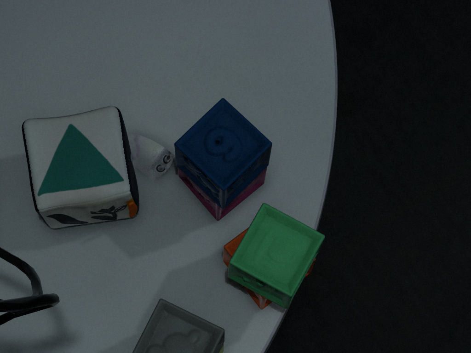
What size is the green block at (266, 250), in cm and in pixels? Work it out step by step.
Actual size: about 5.5 cm
Edges: (242, 237), (306, 273)
Size in pixels = sqrt((306 - 242)^2 + (273 - 237)^2) = 73 px
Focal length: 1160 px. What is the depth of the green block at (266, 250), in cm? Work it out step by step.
Depth = focal length * actual size / size in pixels = 1160 * 5.5 / 73 = 87.4 cm
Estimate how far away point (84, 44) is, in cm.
104.1
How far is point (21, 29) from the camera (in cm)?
104.4
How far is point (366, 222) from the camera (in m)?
1.768
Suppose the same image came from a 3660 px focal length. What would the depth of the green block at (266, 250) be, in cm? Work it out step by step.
Depth = focal length * actual size / size in pixels = 3660 * 5.5 / 73 = 275.8 cm
